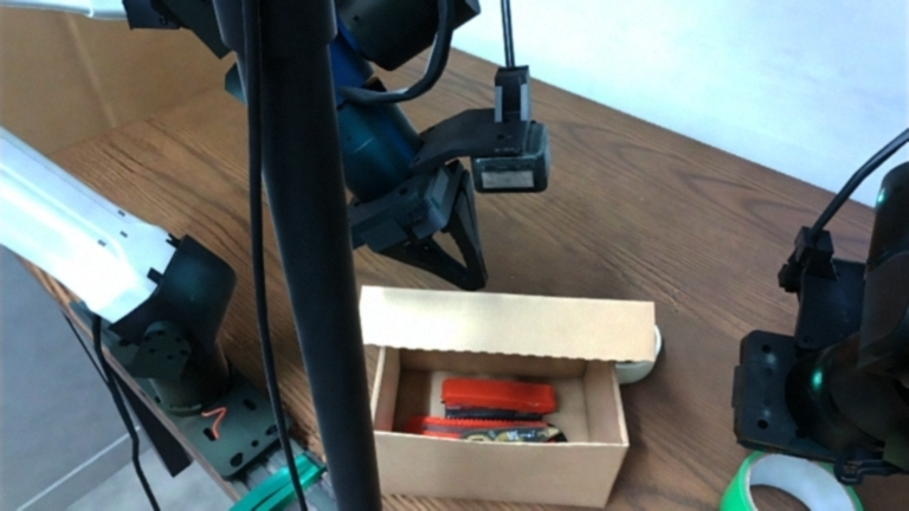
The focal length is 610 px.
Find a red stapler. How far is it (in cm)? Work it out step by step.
Position in the image: (508, 402)
Opposite edges: (441, 398), (555, 402)
Apparent span = √((555 − 441)² + (402 − 398)²) = 114 px
True span ≈ 10.2 cm
Depth = focal length × true span / apparent span = 610 × 10.2 / 114 = 54.6 cm
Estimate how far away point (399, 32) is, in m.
0.311
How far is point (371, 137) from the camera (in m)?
0.346
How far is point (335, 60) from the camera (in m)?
0.330
